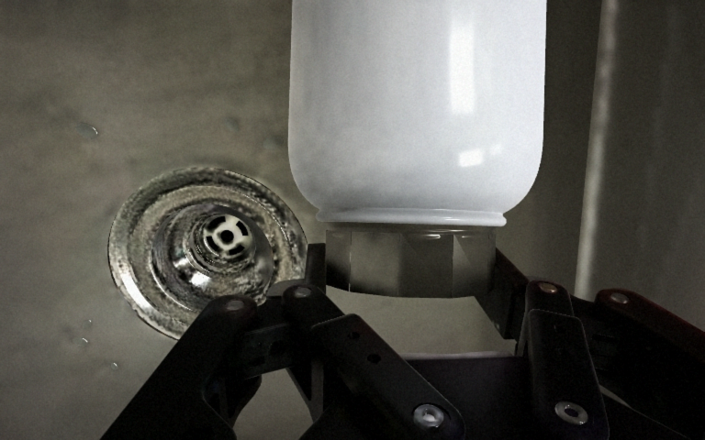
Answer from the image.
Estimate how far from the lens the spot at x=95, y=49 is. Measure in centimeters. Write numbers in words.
twenty-three centimetres
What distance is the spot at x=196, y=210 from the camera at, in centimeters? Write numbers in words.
thirty centimetres
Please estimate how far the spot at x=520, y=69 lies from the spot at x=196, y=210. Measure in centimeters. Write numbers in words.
twenty-five centimetres
